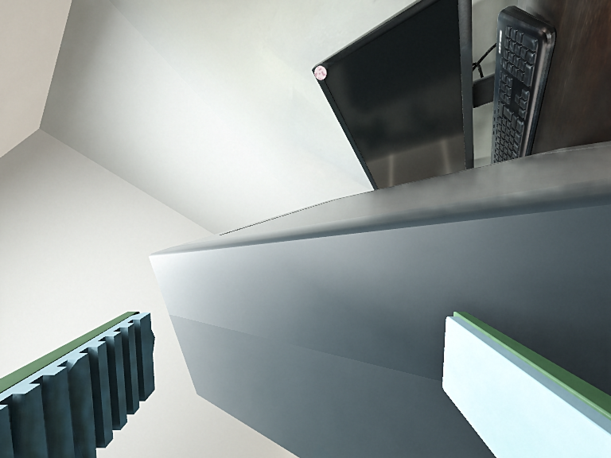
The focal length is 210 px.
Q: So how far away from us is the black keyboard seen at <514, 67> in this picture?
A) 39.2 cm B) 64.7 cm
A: A)
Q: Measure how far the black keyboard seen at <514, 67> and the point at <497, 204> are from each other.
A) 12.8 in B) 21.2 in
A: B)
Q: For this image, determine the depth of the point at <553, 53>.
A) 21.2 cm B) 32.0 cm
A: B)
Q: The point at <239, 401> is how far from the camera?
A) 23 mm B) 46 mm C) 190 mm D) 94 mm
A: C)
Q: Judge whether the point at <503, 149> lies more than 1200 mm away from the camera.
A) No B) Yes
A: A)
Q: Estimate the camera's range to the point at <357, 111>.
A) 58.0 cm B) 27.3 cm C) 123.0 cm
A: A)
